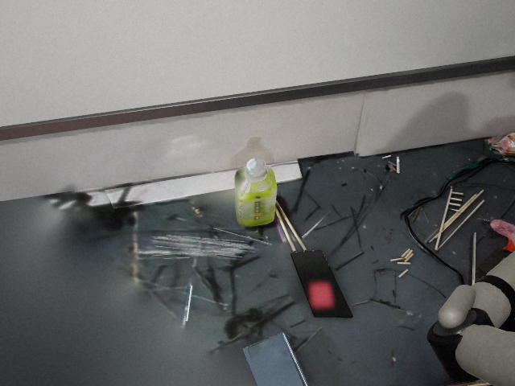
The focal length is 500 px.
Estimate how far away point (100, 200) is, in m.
1.28
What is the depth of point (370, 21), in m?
0.97
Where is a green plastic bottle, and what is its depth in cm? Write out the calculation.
Position in the image: (261, 195)
Edge pixels: (235, 196), (276, 195)
Apparent size = √((276 - 235)² + (196 - 195)²) = 41 px
Actual size ≈ 9.3 cm
Depth = focal length · actual size / apparent size = 500 · 9.3 / 41 = 113.4 cm
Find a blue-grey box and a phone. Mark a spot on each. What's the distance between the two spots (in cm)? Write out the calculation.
Blue-grey box: pixel (274, 359), depth ≈ 100.2 cm
Phone: pixel (322, 293), depth ≈ 111.6 cm
Gap across the image ≈ 15.5 cm
Depth gap = 111.6 - 100.2 = 11.4 cm
Straight-line distance = √(gap across the image² + depth gap²) = √(15.5² + 11.4²) = 19.2 cm
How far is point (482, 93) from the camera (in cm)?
119.7
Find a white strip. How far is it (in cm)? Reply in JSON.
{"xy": [133, 195], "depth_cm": 127.9}
